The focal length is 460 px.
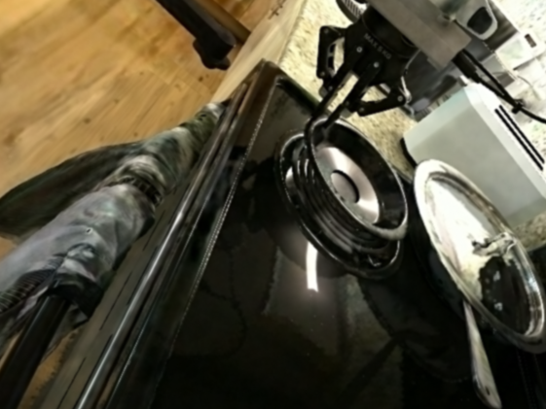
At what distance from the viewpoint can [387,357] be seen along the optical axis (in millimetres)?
492

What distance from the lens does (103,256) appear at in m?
0.41

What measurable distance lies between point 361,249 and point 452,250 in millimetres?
138

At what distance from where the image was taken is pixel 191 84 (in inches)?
83.36

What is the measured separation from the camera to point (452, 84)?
106.5cm

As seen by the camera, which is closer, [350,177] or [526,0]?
[350,177]

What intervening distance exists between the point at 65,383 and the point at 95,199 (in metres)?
0.17

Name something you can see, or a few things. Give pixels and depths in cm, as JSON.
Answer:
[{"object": "pan lid", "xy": [509, 270], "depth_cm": 66.2}, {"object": "drip pan", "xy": [342, 163], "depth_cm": 61.1}, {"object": "grey green towel", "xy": [18, 222], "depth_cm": 60.8}, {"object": "frying pan", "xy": [429, 257], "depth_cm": 57.9}]

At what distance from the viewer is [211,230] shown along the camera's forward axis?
1.378ft

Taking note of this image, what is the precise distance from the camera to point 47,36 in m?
1.72

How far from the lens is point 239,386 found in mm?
364

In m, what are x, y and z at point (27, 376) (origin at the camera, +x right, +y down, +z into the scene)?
(-0.171, 0.121, 0.337)

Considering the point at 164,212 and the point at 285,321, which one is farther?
the point at 164,212

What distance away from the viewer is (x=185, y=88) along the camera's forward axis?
207.1 cm

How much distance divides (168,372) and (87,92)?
5.157ft

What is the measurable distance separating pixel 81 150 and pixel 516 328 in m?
1.38

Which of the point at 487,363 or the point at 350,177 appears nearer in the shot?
the point at 487,363

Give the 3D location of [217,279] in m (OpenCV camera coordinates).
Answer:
(-0.048, 0.065, 0.407)
